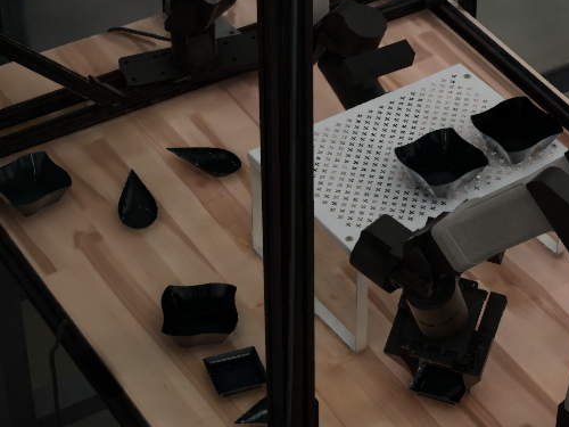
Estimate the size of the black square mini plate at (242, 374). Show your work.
Physical span ≈ 6.1 cm
Edge pixels: (210, 378), (262, 365)
Span in pixels = √((262 - 210)² + (378 - 365)²) = 54 px
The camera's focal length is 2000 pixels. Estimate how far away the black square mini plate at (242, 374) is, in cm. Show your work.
Depth = focal length × physical span / span in pixels = 2000 × 6.1 / 54 = 225.9 cm
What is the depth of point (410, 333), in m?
2.20
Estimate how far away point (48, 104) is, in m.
2.66
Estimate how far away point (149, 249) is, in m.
2.46
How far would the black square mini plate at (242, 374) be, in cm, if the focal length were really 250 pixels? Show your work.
Depth = focal length × physical span / span in pixels = 250 × 6.1 / 54 = 28.2 cm
